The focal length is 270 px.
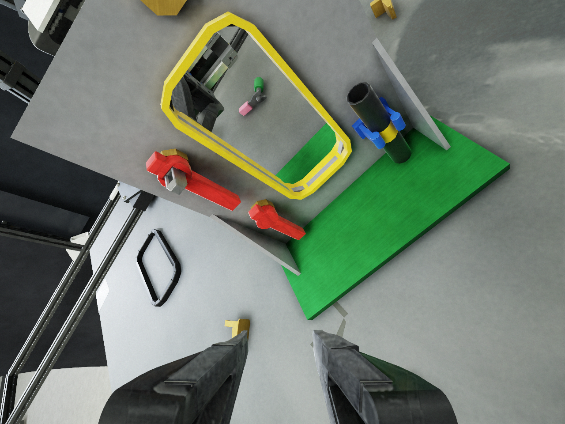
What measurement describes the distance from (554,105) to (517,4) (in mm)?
111

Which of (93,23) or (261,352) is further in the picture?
(261,352)

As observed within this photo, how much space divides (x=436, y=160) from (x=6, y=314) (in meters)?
1.03

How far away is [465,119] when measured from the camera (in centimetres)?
23.1

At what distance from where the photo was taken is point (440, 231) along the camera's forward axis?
0.21 m

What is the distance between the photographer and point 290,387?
0.810 feet

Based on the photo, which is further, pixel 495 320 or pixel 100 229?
pixel 100 229

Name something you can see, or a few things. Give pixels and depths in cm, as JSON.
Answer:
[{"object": "black tube", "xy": [368, 107], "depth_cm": 18.3}, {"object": "lever", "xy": [199, 183], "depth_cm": 18.0}, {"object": "red turning handle", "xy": [263, 216], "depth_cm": 22.7}, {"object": "gasket", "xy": [165, 248], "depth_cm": 45.1}, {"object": "golden-yellow angled block", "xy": [384, 4], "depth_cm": 31.5}, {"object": "red bar", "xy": [176, 179], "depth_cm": 16.0}]

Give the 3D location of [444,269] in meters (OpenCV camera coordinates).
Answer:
(0.121, 0.043, 0.203)

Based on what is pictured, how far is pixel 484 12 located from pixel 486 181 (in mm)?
177

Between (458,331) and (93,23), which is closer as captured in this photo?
(93,23)

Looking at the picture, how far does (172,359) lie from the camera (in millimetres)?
362

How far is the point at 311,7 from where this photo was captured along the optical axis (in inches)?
5.90

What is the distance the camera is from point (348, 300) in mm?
240

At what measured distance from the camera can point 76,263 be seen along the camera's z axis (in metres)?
0.71

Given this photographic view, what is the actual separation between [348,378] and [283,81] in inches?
16.58

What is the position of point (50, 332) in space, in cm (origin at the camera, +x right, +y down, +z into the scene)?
(-70.4, 36.5, 82.6)

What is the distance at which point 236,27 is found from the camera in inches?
23.95
